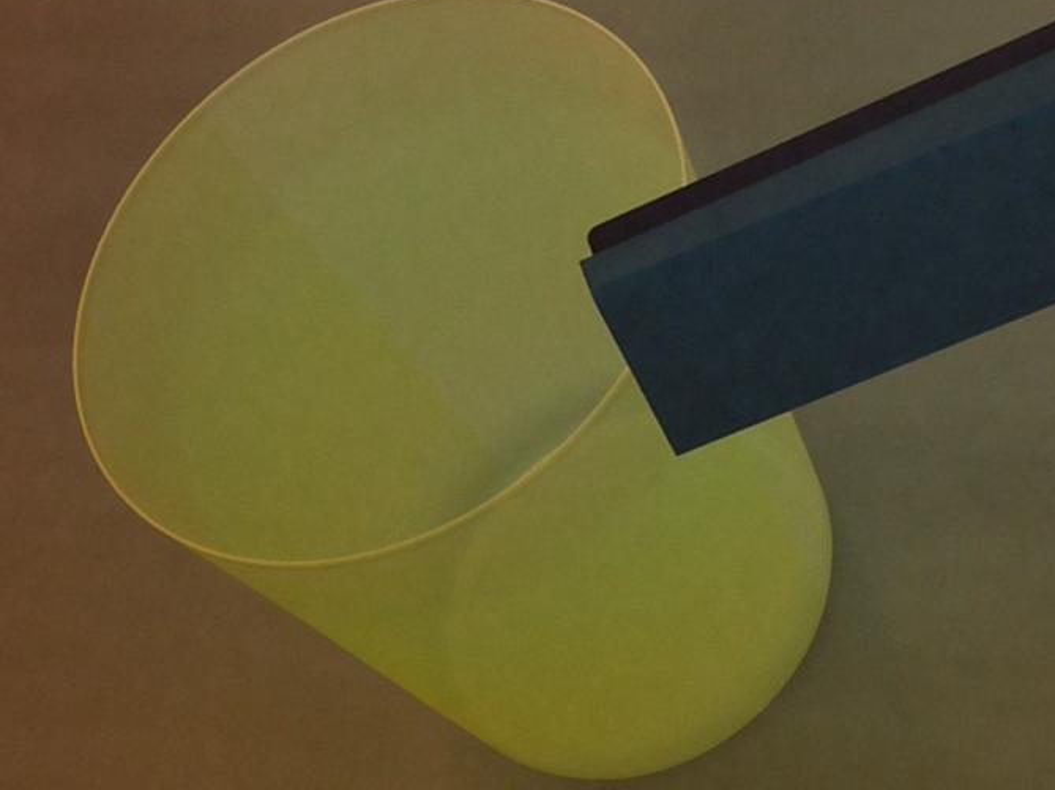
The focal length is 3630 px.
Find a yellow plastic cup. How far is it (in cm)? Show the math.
Location: (582, 585)
Endpoints: (167, 137), (831, 572)
Size in pixels = sqrt((831 - 167)^2 + (572 - 137)^2) = 794 px
Physical size ≈ 9.8 cm
Depth = focal length * physical size / size in pixels = 3630 * 9.8 / 794 = 44.8 cm
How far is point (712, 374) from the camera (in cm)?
26.3
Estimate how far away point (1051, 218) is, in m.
0.259
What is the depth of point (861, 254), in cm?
25.7
